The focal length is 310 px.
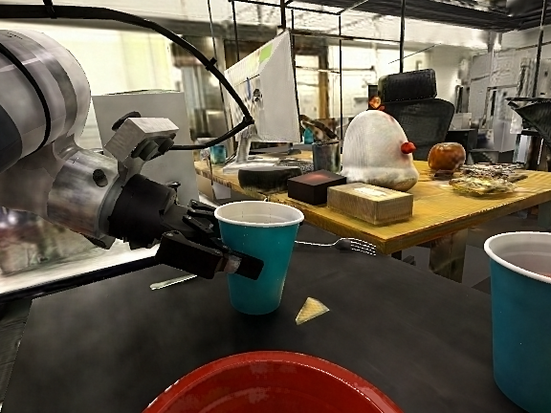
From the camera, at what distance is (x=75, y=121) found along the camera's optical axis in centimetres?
29.3

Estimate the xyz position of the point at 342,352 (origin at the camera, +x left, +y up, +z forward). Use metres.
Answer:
(-0.065, -0.142, 0.301)

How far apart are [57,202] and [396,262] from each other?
447 millimetres

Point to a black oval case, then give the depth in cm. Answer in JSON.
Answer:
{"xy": [271, 175], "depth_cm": 86.9}

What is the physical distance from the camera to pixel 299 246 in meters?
0.54

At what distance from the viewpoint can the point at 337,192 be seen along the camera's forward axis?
66.4cm

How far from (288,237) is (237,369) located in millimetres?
144

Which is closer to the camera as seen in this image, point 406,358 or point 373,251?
point 406,358

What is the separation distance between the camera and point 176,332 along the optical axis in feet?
1.13

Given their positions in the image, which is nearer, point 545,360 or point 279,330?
point 545,360

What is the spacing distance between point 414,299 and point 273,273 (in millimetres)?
181

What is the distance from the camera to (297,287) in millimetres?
424

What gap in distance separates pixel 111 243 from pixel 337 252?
1.128ft

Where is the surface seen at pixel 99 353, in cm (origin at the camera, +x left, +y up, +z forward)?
(18.4, -15.4, 31.7)

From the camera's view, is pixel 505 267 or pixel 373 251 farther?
pixel 373 251

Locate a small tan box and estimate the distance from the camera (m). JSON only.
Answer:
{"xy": [360, 206], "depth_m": 0.598}

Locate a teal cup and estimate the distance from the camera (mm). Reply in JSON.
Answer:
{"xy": [279, 228], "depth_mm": 319}

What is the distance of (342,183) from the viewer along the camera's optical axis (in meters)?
0.74

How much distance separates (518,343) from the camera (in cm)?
22.3

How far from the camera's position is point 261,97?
1223 mm
